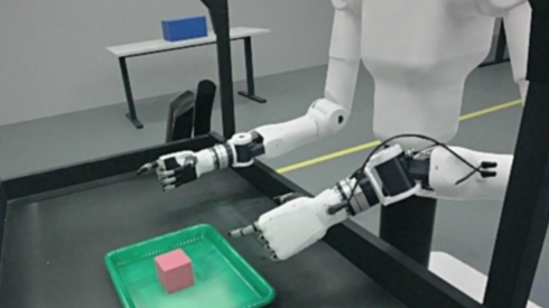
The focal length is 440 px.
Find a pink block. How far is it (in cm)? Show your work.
Location: (180, 274)
Edges: (168, 253), (181, 289)
Size in the image = √((181 - 168)² + (289 - 253)²) = 38 px
Physical size ≈ 7.9 cm
Depth = focal length · physical size / size in the image = 440 · 7.9 / 38 = 91.5 cm
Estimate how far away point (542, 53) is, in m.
0.48
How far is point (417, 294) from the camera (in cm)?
74.4
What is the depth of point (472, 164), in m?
0.65
